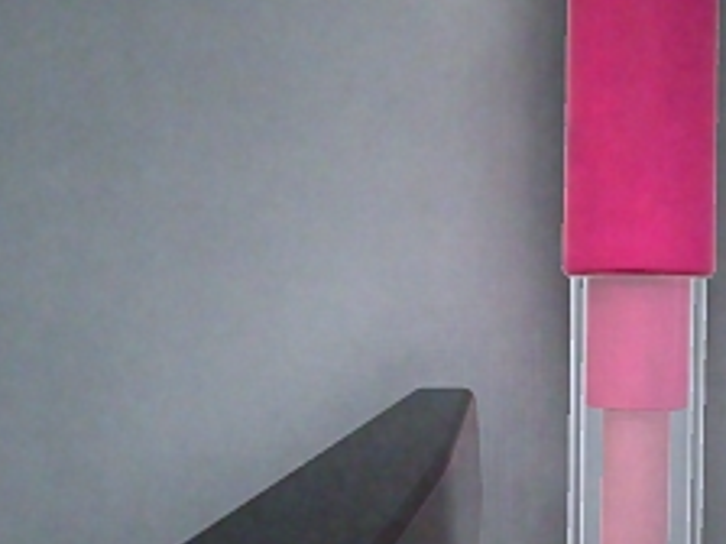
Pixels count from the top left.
Say how far the surface at <455, 467> is from the surface at <439, 474>. Answer in millimeters.
Answer:
4
Give an estimate of the distance between the surface at <578, 131> and the surface at <623, 176>. Answer in millimeters.
Answer:
5
Based on this photo, what's the distance between the surface at <316, 461> and the surface at <666, 121> (millimeters)?
Answer:
34
